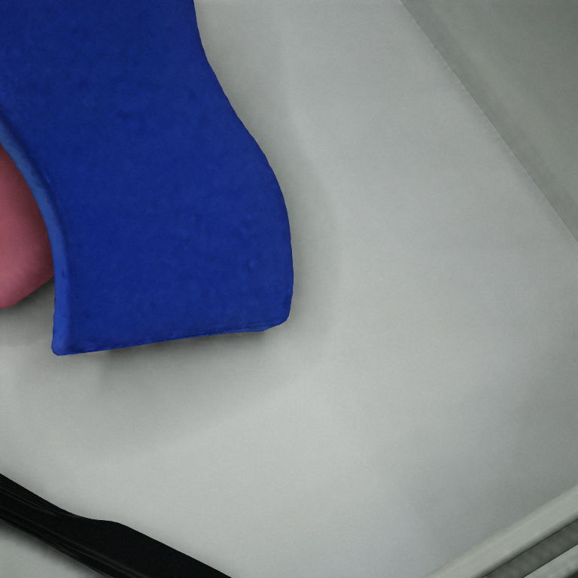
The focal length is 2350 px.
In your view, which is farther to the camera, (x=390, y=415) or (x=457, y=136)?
(x=457, y=136)

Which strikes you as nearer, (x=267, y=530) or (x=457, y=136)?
(x=267, y=530)

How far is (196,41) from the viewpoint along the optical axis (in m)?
0.640

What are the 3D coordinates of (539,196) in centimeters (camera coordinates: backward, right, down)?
(-66.9, 7.1, -2.6)

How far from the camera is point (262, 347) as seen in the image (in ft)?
2.096

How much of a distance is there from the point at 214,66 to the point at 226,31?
1.3 centimetres

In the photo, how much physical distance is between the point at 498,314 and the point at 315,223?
57 millimetres

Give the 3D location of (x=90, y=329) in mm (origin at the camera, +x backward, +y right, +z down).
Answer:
(-606, -51, 10)

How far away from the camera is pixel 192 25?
2.103 ft

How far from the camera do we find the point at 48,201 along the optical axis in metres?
0.611

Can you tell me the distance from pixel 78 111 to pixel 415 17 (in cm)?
12.4

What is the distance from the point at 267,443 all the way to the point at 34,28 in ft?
0.414

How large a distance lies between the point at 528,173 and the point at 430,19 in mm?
55

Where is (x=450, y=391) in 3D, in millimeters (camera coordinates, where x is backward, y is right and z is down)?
(-639, 44, 28)

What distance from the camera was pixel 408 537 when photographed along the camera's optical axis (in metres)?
0.619

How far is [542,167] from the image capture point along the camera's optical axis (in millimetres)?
668

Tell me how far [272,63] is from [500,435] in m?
0.130

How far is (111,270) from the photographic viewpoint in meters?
0.609

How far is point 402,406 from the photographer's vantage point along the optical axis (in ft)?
2.085

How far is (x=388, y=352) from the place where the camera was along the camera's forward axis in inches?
25.29

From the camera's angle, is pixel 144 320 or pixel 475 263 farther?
pixel 475 263
